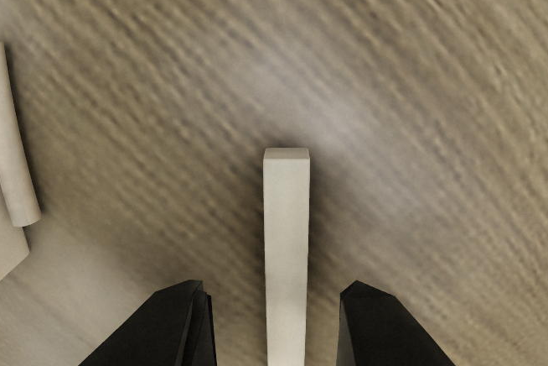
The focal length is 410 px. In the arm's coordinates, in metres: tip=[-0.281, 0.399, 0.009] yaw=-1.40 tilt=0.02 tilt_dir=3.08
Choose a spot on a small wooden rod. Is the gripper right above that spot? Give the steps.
Small wooden rod: at (12, 189)
Spot straight below the gripper: (275, 301)
Gap right in the picture ≈ -0.067 m
Gap up in the picture ≈ 0.027 m
Picture right, in the arm's axes = (cos(yaw), sin(yaw)) = (cos(-1.40), sin(-1.40)) = (0.170, -0.985)
Picture up, in the arm's axes = (-sin(yaw), cos(yaw)) = (0.985, 0.170)
Move = gap right · picture right + gap up · picture up = -0.067 · (0.170, -0.985) + 0.027 · (0.985, 0.170) = (0.015, 0.071) m
Target = tip + move = (-0.281, 0.399) + (0.015, 0.071) = (-0.266, 0.470) m
Length of the move = √(0.015² + 0.071²) = 0.073 m
Lined up (within 0.02 m)? 0.073 ≥ 0.02, so no
